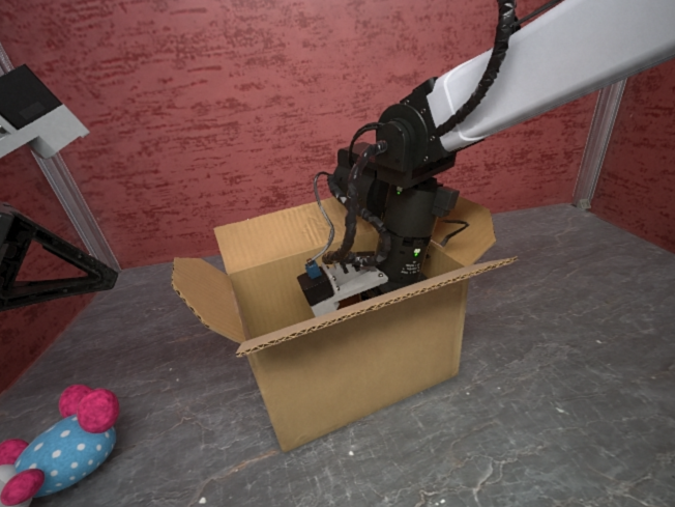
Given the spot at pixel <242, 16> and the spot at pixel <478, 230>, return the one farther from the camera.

the spot at pixel <242, 16>

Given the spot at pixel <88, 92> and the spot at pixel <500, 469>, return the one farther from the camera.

the spot at pixel <88, 92>

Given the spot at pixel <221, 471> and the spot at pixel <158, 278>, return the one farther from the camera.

the spot at pixel <158, 278>

